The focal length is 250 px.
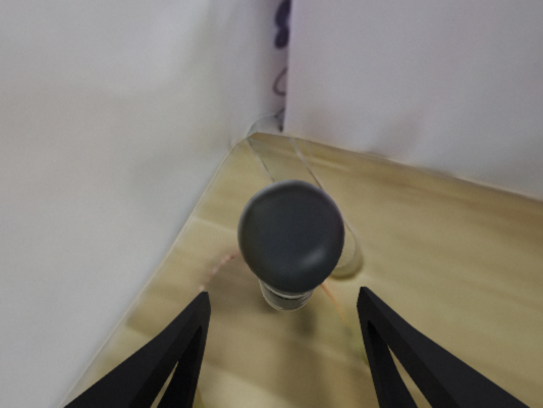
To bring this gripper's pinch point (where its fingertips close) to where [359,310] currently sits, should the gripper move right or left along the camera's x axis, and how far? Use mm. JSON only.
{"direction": "right", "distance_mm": 37}

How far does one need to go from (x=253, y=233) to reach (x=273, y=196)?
1.8cm

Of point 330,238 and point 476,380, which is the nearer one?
point 476,380

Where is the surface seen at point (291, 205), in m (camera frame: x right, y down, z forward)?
(0.008, 0.001, 0.100)

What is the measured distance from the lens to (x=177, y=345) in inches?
3.53

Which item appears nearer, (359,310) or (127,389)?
(127,389)

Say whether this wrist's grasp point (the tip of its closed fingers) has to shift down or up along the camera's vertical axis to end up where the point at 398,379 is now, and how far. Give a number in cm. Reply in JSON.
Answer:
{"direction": "down", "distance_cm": 2.3}

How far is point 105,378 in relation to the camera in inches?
2.81

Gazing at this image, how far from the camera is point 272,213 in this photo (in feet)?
0.321

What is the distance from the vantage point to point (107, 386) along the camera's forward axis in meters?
0.069

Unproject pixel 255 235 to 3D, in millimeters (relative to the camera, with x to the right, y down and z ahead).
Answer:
(-6, 12, 94)

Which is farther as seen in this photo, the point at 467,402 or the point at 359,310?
the point at 359,310

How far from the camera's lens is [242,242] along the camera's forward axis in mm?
92

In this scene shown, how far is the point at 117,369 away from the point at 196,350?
0.132 ft

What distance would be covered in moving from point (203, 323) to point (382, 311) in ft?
0.257

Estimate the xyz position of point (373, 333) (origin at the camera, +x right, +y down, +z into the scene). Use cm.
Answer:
(4.5, 5.7, 11.0)

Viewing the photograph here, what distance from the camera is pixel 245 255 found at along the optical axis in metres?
0.090

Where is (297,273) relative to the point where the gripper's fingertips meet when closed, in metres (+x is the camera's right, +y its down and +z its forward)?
(0.003, -0.023, -0.040)

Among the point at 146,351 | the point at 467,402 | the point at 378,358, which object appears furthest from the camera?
the point at 378,358

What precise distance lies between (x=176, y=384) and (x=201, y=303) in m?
0.031

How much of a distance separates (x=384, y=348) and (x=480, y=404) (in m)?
0.050

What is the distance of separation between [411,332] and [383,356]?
2.8 centimetres

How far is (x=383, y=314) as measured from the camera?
96 millimetres

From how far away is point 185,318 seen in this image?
10.0 centimetres

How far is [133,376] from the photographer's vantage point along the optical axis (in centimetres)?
7.2

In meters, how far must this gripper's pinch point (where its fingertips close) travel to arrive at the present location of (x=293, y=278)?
0.046

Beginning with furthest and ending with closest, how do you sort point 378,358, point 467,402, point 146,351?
point 378,358 → point 146,351 → point 467,402
